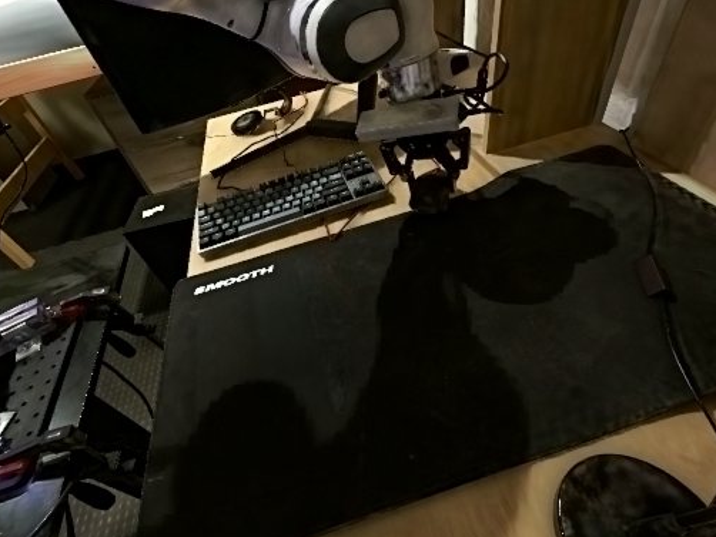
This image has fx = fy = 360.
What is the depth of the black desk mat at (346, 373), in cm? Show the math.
Real size: about 61.9 cm
Opposite edges: (150, 443), (637, 270)
Size in the image = sqrt((637 - 150)^2 + (443 - 270)^2) = 517 px
Depth = focal length * real size / size in the image = 360 * 61.9 / 517 = 43.1 cm
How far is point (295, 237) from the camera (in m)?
0.65
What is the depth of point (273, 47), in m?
0.48
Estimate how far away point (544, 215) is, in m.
0.55
